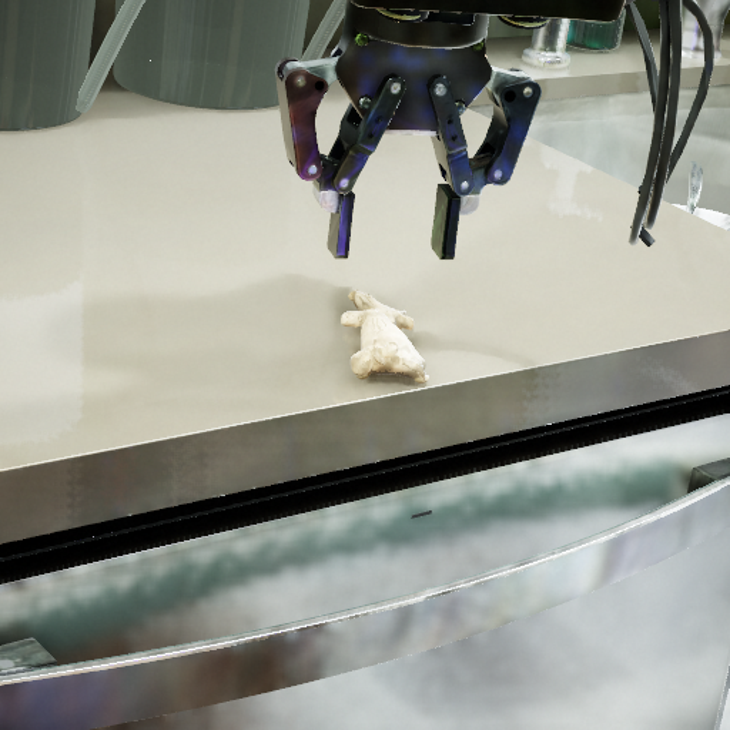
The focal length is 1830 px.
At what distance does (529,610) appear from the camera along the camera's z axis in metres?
1.023

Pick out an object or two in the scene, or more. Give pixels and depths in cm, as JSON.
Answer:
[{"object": "tan ginger root", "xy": [381, 337], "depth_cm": 97.5}]

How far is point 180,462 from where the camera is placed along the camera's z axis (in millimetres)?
893

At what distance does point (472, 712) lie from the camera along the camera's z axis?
3.644ft

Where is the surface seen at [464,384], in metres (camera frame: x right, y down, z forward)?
(0.053, 0.010, 0.987)

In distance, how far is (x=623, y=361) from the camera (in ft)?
3.466

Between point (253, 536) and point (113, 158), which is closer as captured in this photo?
point (253, 536)

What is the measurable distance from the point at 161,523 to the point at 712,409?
38.8 cm

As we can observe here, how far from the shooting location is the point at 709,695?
4.106 ft

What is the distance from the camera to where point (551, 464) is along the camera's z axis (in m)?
1.063

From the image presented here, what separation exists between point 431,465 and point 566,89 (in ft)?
2.227

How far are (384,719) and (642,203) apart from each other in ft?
1.201

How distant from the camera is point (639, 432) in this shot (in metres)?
1.102

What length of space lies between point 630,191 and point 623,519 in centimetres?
30.6

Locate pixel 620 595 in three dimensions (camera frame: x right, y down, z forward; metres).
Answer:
(0.161, 0.145, 1.151)

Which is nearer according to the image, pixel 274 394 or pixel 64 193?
pixel 274 394

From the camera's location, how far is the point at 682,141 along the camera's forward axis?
36.77 inches

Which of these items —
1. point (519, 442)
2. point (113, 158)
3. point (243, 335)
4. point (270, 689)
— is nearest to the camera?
point (270, 689)
